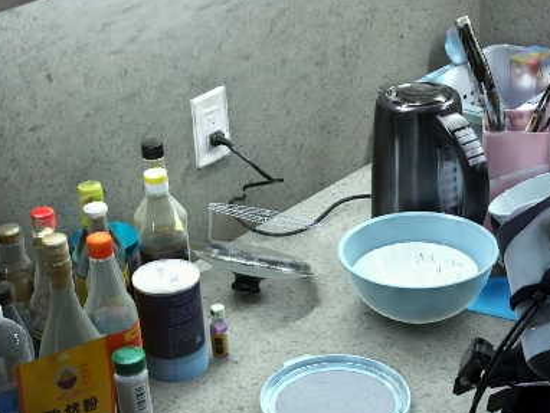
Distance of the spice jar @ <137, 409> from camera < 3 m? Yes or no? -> yes
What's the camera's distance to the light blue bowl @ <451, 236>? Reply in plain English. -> Approximately 1.81 m.
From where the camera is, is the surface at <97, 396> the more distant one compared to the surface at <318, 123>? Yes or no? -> no
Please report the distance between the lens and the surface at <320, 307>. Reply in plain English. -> I'd estimate 1.78 m.
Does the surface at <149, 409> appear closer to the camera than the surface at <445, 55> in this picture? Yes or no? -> yes
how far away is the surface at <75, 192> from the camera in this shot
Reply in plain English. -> About 1.70 m from the camera.
